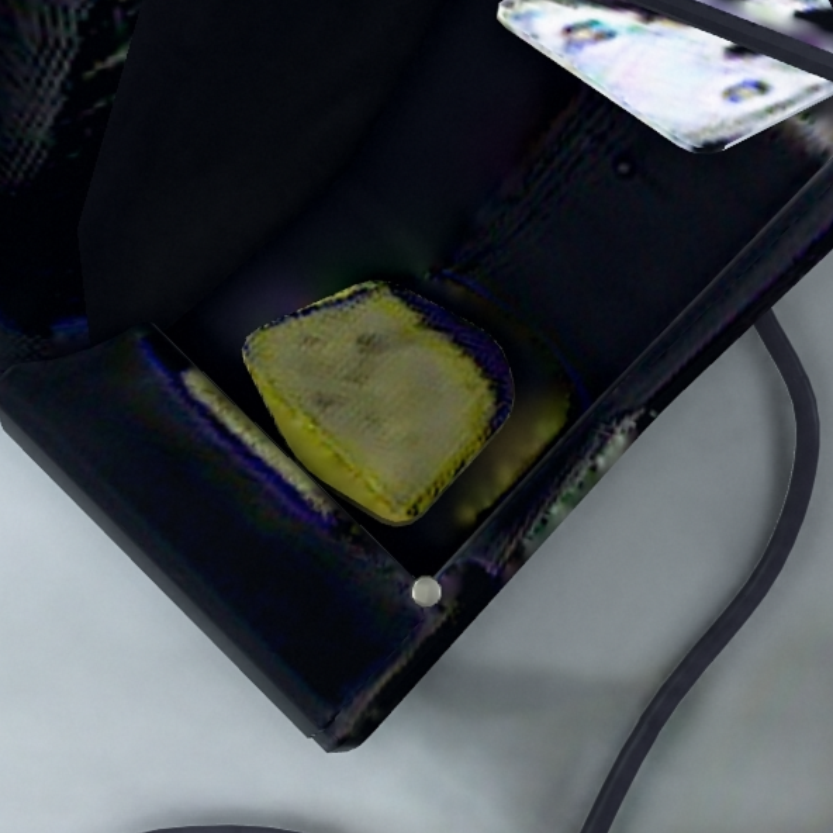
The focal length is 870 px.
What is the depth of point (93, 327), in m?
0.120
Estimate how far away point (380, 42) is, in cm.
12.1
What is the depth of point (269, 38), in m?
0.100
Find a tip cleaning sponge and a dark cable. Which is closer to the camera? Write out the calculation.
Tip cleaning sponge: at (370, 401), depth ≈ 13.0 cm
Dark cable: at (795, 498), depth ≈ 16.3 cm
Compare the depths: 13.0 < 16.3
Closer: tip cleaning sponge
